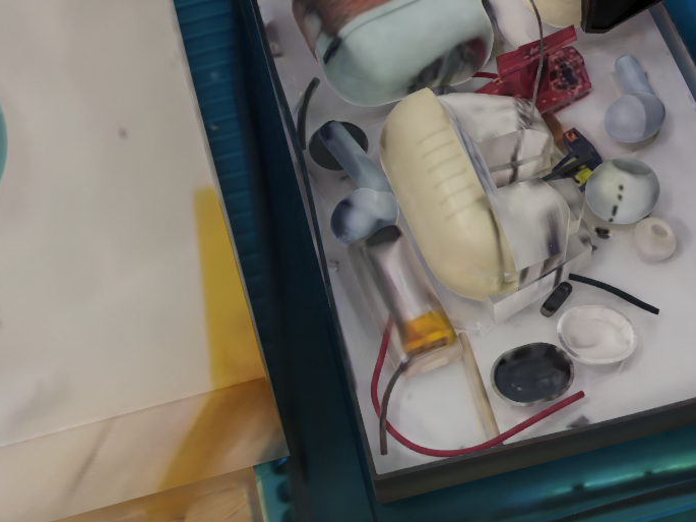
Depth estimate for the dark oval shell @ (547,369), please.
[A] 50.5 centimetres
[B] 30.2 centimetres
[B] 30.2 centimetres

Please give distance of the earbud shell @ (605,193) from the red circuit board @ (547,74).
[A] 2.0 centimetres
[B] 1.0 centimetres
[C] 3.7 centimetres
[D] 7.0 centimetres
[C] 3.7 centimetres

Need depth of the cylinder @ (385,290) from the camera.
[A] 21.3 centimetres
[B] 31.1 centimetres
[B] 31.1 centimetres

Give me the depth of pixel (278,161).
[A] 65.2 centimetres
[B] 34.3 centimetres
[B] 34.3 centimetres

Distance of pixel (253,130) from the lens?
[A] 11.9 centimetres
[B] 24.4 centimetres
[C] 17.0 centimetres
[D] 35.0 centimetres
[D] 35.0 centimetres

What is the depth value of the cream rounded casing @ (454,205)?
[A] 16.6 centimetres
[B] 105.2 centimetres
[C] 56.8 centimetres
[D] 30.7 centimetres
[D] 30.7 centimetres

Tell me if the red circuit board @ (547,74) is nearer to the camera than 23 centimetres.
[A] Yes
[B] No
[B] No

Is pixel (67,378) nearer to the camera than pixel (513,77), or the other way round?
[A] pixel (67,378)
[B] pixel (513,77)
[A] pixel (67,378)

